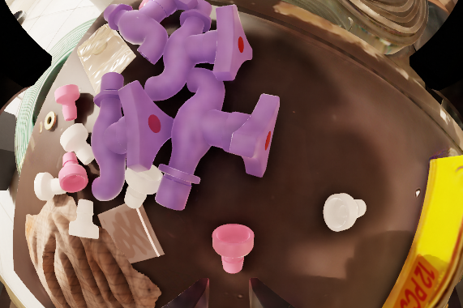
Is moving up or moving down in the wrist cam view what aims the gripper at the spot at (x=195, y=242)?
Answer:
up
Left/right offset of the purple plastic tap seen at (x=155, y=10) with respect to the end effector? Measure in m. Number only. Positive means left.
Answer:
+0.057
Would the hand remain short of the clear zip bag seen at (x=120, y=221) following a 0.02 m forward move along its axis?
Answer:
yes
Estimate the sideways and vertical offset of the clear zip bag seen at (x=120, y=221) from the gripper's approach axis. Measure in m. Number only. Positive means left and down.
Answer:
(+0.080, -0.023)
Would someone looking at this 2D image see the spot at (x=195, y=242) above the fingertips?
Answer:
yes
